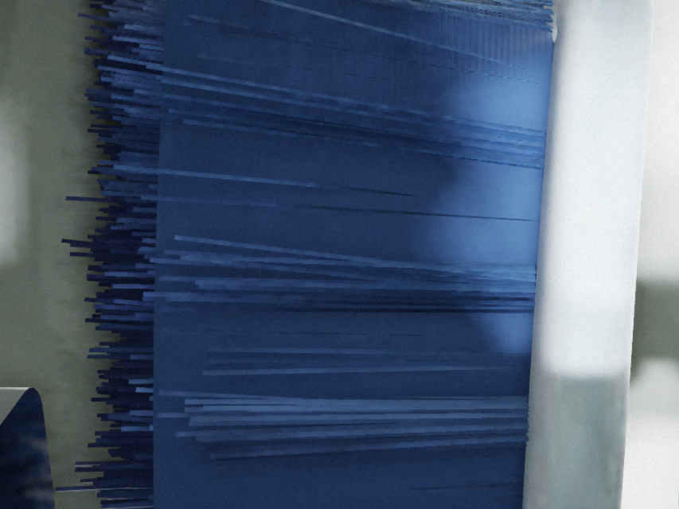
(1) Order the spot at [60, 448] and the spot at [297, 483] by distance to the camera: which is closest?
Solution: the spot at [297, 483]
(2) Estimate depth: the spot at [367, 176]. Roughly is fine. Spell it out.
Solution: four inches
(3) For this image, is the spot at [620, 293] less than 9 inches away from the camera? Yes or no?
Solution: yes
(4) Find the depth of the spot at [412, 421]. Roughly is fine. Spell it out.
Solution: four inches
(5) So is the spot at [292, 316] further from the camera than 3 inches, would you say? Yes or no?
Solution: yes
